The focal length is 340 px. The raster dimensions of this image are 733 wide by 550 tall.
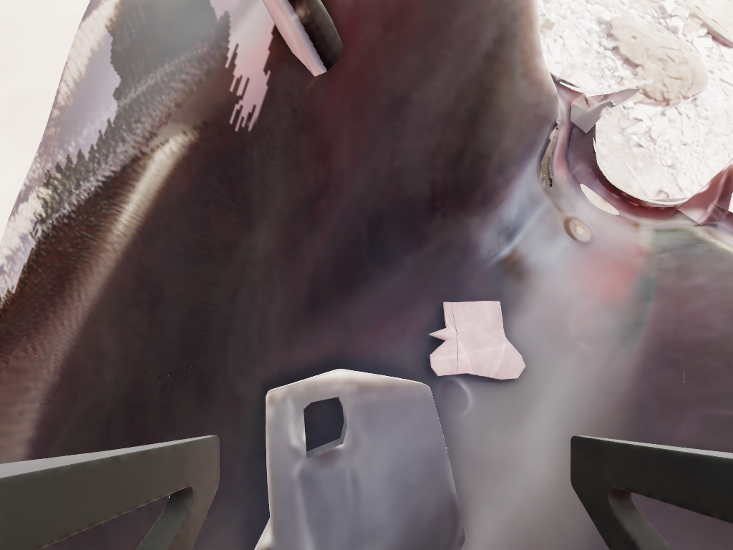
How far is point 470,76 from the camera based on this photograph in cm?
16.1

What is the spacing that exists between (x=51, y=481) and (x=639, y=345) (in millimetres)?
304

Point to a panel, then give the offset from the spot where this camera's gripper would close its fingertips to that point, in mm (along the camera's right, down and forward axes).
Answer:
(324, 498), offset (-30, 63, 77)

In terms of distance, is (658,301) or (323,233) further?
(658,301)

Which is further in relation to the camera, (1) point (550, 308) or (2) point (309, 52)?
(1) point (550, 308)

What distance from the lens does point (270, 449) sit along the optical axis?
0.562 feet

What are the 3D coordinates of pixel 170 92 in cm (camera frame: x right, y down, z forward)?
(-6.1, -5.7, 10.5)

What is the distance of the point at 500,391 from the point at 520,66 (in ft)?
0.66

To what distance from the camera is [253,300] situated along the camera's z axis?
0.16 m

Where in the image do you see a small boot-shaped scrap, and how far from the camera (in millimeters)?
[482, 321], 232 millimeters

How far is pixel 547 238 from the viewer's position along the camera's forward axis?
29.2cm

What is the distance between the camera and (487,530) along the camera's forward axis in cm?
19.4

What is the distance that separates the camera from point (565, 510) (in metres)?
0.19

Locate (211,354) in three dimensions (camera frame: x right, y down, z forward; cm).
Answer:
(-7.3, 3.7, 16.0)

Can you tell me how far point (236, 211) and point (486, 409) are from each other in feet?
0.64

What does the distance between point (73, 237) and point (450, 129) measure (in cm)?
16.9

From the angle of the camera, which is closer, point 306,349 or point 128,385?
point 128,385

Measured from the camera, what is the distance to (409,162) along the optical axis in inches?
6.54

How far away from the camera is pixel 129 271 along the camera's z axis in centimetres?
12.7
